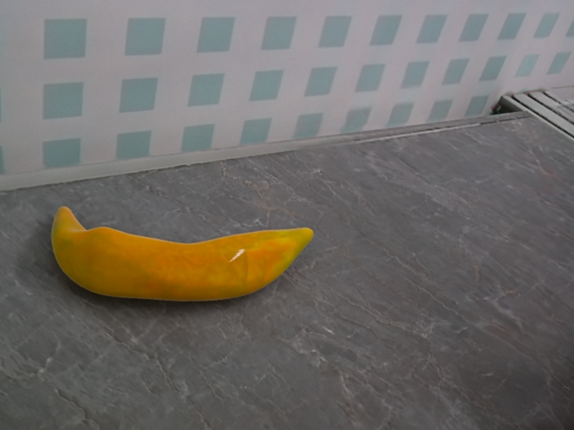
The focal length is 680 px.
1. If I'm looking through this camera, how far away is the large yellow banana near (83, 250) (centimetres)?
39.4
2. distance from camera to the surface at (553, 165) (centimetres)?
69.0
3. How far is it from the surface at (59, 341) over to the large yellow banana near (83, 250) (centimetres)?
5.4
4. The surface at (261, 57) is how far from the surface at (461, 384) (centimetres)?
31.8
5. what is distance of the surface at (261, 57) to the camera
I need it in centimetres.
58.5
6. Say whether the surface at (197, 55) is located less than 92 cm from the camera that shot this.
yes
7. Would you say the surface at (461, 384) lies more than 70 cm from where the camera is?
no
